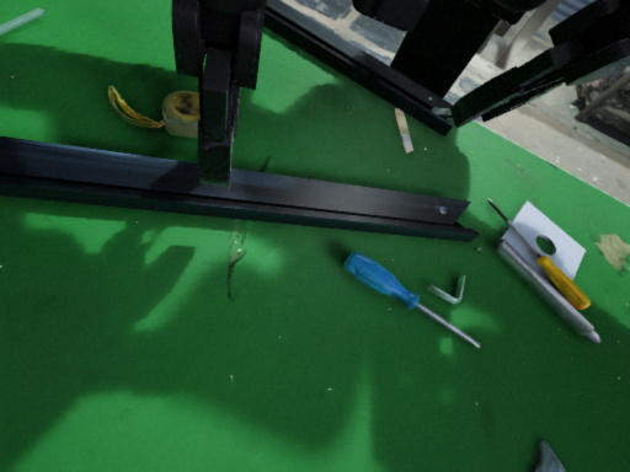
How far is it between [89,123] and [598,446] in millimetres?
702

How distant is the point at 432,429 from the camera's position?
12.52 inches

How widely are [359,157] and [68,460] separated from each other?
0.453 m

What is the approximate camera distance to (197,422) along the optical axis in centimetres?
26.9

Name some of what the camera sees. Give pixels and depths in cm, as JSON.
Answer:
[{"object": "beige strip", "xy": [406, 143], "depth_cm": 52.2}, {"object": "black metal bar", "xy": [374, 204], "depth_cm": 40.3}, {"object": "blue screwdriver", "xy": [390, 287], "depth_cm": 35.7}, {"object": "silver metal tube", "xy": [578, 321], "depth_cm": 41.6}, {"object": "white plate", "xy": [538, 224], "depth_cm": 50.6}]

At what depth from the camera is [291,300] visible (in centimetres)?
34.3

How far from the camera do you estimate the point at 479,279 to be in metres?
0.428

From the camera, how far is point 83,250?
310 mm

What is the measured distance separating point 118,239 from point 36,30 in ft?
1.144

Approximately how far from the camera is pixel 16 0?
444 millimetres

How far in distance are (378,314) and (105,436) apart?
273 mm

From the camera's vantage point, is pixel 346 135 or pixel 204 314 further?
pixel 346 135

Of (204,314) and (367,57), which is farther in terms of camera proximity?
(367,57)

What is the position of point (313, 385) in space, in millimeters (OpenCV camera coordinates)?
(-2, 146, 308)

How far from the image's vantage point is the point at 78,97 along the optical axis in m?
0.394

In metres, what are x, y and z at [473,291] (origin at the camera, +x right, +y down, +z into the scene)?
(0.208, 0.074, 0.415)

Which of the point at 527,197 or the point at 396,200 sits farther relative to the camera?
the point at 527,197

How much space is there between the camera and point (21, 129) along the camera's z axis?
353 mm
